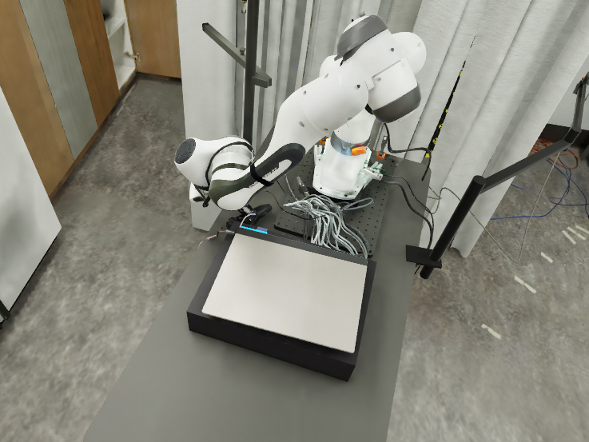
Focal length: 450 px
Input: If you measured straight from the cabinet door at x=58, y=61 to the laptop at x=308, y=276 with a ruler, what would you get? Use meters. Answer in a sentence.
Output: They're about 1.84m apart.
Input: Can you tell me whether the laptop at x=308, y=276 or the cabinet door at x=58, y=61 is closer to the camera? Answer in a sentence.
Output: The laptop is closest.
Input: Depth to the point at x=415, y=19, please. Use meters. Answer in a sentence.
Output: I'd say 1.66m.
Input: Is the point at x=466, y=129 out past 2.9m from the camera? Reply YES or NO.
Output: NO
Input: What's the distance from my viewpoint to the point at x=292, y=177? Use meters. Tell me briefly.
Output: 1.50m from the camera.
